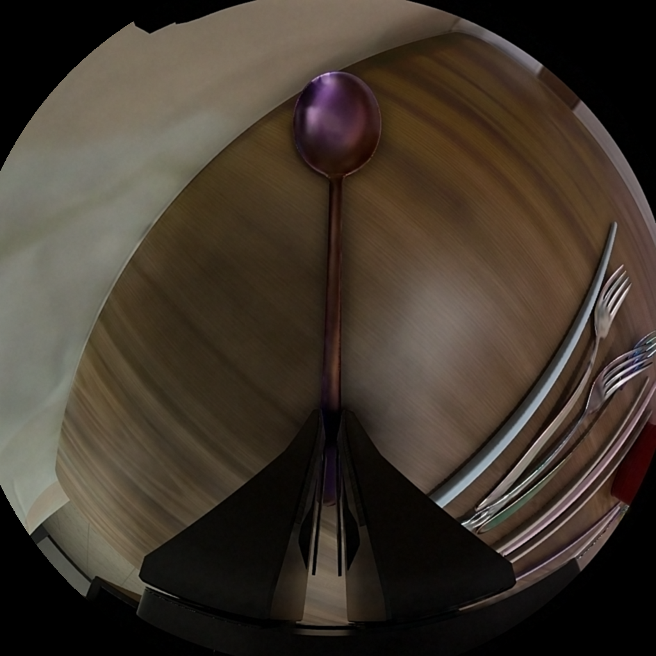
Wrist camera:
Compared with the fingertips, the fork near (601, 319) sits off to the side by 6 inches right.
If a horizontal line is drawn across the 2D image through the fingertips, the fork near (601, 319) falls above it.
